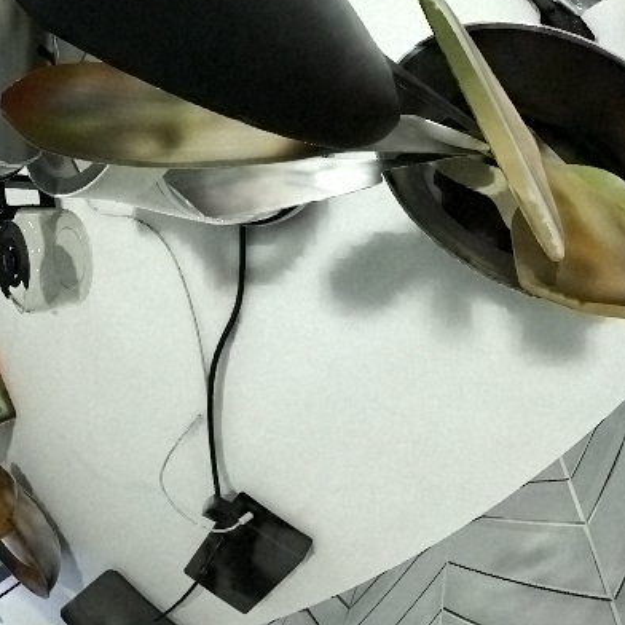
So how far away from us is the coffee jar at (29, 271) in this picture (inches)? Round it. Digits only. 17
In this image, which is closer: the black skimmer at (268, 62) or the point at (587, 404)? black skimmer at (268, 62)
Could you estimate how far the point at (251, 27) is from the camera (inches)? Round it. Digits only. 2
which one is more distant the point at (498, 238) or the point at (260, 530) point at (260, 530)
